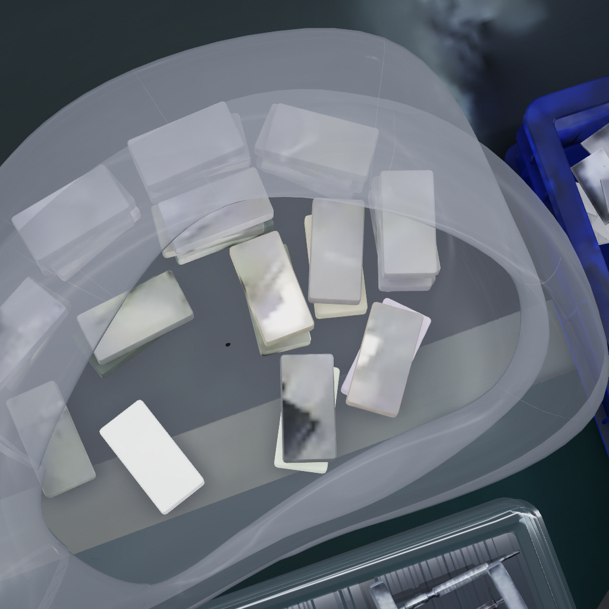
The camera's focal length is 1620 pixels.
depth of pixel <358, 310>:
90.9 centimetres
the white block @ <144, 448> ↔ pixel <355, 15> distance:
28.8 centimetres
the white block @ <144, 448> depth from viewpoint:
88.9 centimetres
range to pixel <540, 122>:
85.8 centimetres
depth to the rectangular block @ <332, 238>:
90.3 centimetres
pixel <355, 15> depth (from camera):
96.3 centimetres
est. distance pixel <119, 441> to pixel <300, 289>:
13.0 centimetres
